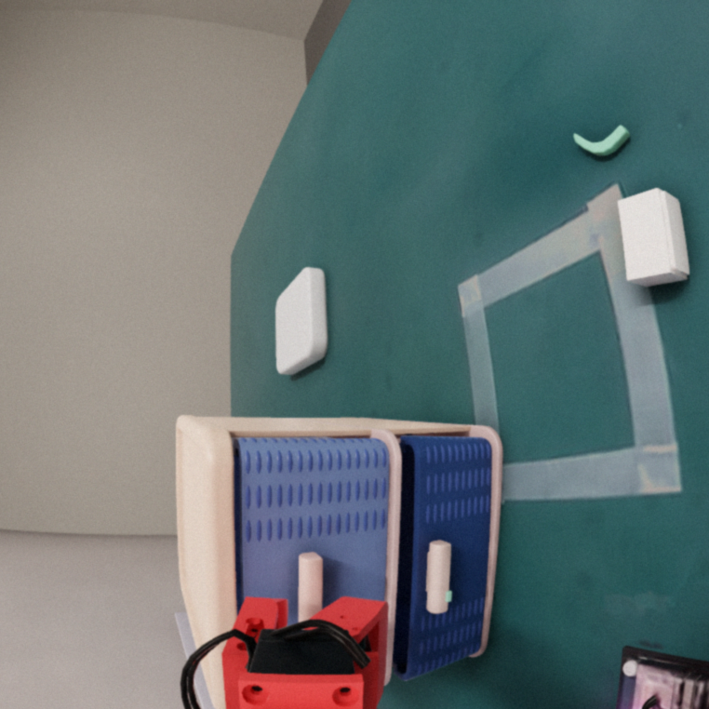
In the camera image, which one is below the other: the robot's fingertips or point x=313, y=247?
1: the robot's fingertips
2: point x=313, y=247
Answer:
1
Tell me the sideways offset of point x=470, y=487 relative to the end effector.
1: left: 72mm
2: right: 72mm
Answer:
2
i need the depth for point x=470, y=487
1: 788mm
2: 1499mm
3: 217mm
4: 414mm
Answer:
3
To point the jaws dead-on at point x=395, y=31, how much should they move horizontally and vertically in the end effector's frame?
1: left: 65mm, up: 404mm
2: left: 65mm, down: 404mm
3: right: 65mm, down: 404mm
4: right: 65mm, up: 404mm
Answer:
4
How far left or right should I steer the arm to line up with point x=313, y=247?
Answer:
left: 9mm
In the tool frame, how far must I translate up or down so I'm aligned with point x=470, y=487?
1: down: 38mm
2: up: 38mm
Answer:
2
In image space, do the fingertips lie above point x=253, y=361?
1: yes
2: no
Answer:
2
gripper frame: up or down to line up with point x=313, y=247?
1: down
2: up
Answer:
2
